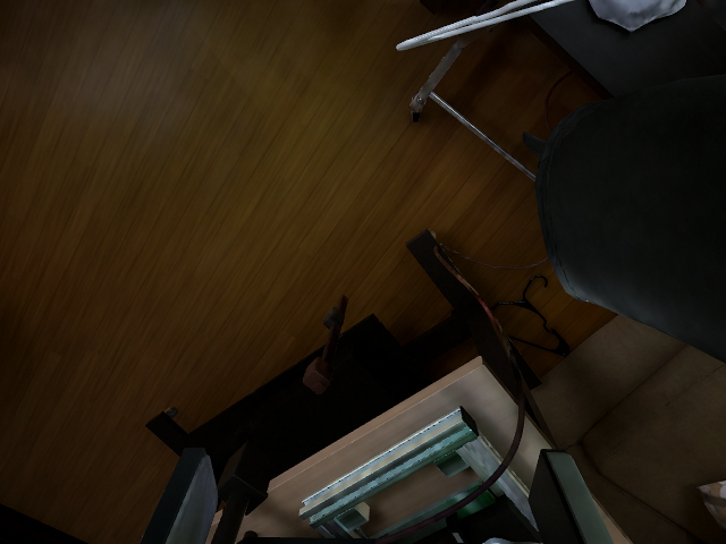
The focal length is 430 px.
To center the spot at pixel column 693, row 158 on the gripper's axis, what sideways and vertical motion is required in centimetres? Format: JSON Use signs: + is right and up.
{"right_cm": 16.1, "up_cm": 5.3}

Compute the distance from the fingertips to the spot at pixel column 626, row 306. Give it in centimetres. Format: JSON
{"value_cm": 21.7}

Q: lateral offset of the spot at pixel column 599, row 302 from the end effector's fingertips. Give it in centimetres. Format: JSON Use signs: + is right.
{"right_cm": 16.4}

